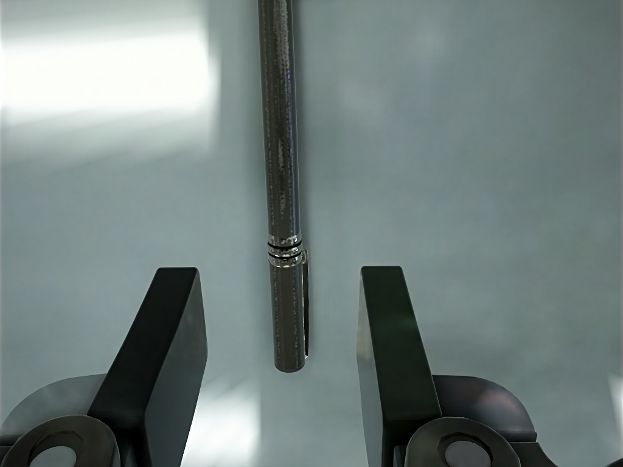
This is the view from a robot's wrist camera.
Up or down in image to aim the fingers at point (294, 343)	down
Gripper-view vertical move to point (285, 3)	up
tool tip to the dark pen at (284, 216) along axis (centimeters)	6
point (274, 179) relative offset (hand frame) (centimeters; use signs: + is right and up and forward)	(+0, +0, +6)
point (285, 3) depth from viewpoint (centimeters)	14
